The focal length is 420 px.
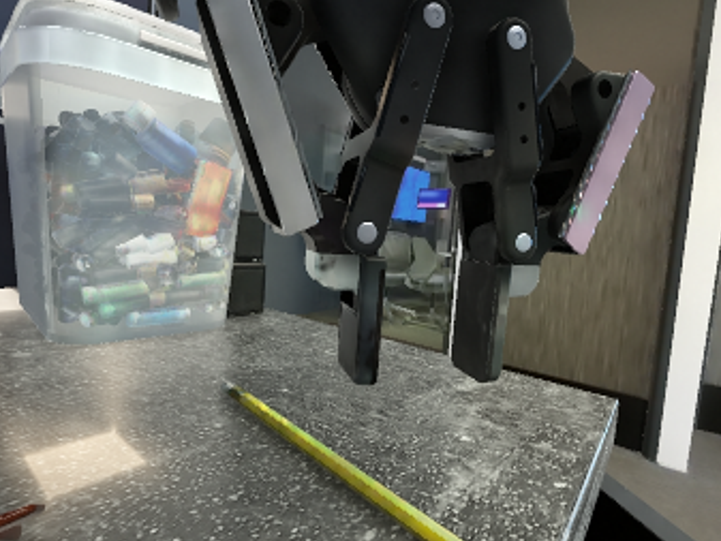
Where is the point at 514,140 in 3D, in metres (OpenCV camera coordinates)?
(0.044, -0.037, 0.118)

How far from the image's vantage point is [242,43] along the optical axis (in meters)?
0.09

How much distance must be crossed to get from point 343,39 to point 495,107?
4.6cm

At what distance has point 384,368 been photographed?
32.2cm

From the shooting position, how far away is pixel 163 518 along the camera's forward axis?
0.494 feet

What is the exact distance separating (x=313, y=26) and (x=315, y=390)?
0.706 feet

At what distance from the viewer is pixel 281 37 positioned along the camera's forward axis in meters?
0.10

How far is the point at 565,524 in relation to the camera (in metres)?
0.16

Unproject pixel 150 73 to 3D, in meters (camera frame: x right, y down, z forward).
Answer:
(-0.154, -0.145, 0.311)

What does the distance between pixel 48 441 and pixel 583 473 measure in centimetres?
24.4

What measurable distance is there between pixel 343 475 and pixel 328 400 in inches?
3.29

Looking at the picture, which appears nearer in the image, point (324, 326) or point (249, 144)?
point (249, 144)

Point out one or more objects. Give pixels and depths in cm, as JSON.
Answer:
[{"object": "yellow pencil", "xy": [435, 537], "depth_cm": 14.2}]

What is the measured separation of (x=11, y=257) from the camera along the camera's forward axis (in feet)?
1.69

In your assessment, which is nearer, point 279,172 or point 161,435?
point 279,172

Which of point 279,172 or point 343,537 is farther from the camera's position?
point 343,537

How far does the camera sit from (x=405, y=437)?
0.720 feet

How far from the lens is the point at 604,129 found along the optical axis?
130 millimetres
